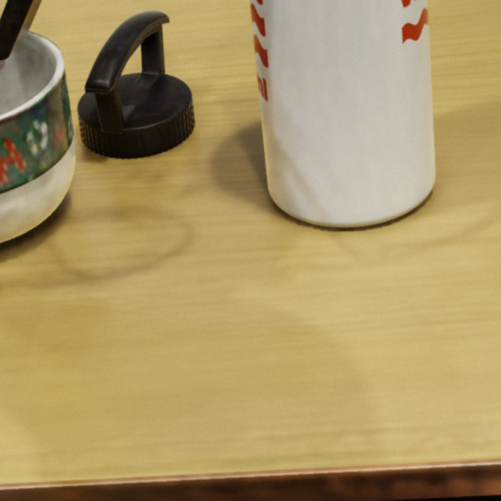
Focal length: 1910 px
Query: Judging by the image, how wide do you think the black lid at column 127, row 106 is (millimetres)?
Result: Around 61mm, I'd say.
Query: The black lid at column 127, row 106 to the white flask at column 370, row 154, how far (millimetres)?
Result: Somewhere around 180mm.
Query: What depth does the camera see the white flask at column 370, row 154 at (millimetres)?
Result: The camera is 984mm from the white flask at column 370, row 154.
